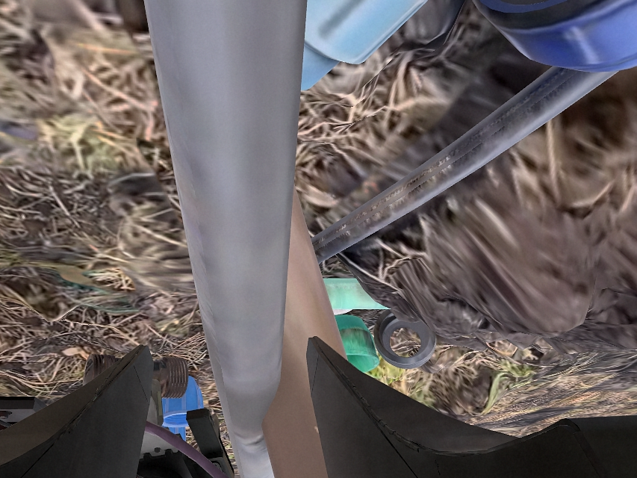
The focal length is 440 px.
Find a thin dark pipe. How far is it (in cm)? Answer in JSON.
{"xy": [517, 127], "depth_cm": 19.4}
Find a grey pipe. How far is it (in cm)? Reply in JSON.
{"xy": [248, 80], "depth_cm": 7.7}
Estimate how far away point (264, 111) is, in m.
0.08
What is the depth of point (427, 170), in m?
0.22
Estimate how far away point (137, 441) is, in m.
0.13
